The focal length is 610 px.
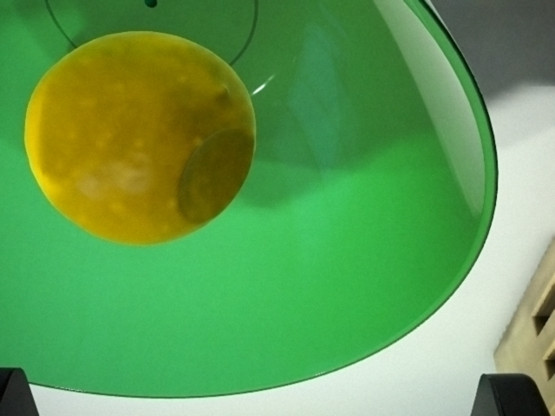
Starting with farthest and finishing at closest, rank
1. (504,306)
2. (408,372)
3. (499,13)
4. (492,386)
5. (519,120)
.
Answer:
(408,372) → (504,306) → (519,120) → (499,13) → (492,386)

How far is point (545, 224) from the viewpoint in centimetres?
23.9

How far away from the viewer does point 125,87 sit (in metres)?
0.145

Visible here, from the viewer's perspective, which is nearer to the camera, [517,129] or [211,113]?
[211,113]

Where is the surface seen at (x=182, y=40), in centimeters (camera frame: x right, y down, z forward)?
(-2.5, -4.4, 16.1)

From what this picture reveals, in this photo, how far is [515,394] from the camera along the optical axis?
3.29 inches

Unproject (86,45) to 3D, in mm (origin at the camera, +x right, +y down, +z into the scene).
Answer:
(-50, -42, 159)

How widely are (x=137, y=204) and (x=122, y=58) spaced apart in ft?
0.118

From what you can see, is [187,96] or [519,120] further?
[519,120]

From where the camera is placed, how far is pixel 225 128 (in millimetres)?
154

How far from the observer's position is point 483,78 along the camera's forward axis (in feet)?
0.612

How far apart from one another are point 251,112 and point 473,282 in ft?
0.508

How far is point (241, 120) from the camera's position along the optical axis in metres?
0.158

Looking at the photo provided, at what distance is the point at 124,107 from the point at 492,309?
0.698 feet

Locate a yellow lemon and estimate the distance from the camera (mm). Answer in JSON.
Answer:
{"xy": [153, 154], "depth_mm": 145}

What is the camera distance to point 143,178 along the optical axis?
0.147 meters

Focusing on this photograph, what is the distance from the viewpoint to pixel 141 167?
0.477 feet

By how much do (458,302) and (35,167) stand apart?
0.667 feet
